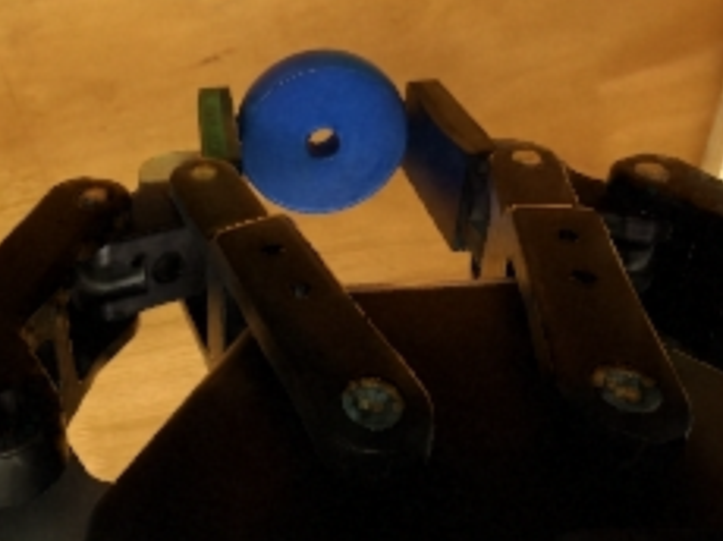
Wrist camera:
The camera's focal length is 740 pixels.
I'd like the distance from the camera to the blue round block located at (322, 99).
15.4 centimeters
Which is the closer of the two, the spot at (183, 102) or the spot at (202, 495)?
the spot at (202, 495)
The spot at (548, 404) and the spot at (576, 80): how much farther off is the second one?
18.9 centimeters
Depth-wise, which is further back, the spot at (513, 89) or the spot at (498, 473)?
the spot at (513, 89)
Estimate how far the blue round block located at (322, 99) lies from the spot at (498, 473) in the physical scene.
9.4 centimeters
Estimate depth: the spot at (482, 445).
8.4 centimeters
The spot at (576, 80) from the spot at (202, 495), distance?
23.9 centimeters
